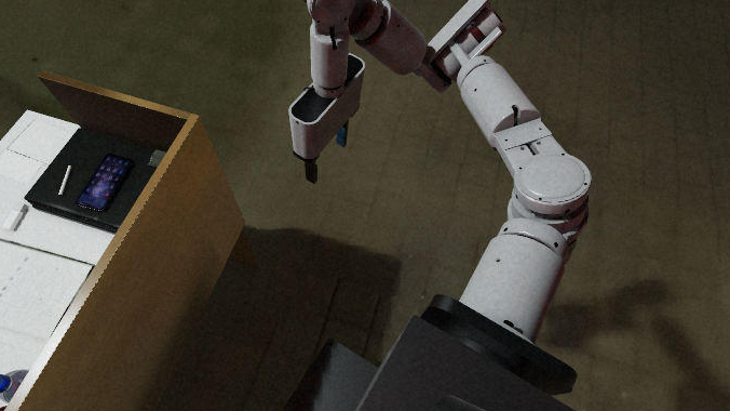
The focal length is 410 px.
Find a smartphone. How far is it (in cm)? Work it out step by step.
Location: (100, 198)
Opposite edges: (88, 208), (122, 156)
Apparent span = sqrt((122 - 88)**2 + (208 - 156)**2) = 62 px
Real span ~ 16.4 cm
Depth = focal length * real span / apparent span = 410 * 16.4 / 62 = 108.5 cm
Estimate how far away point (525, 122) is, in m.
0.542
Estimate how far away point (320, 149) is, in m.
0.669
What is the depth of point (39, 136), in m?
1.159
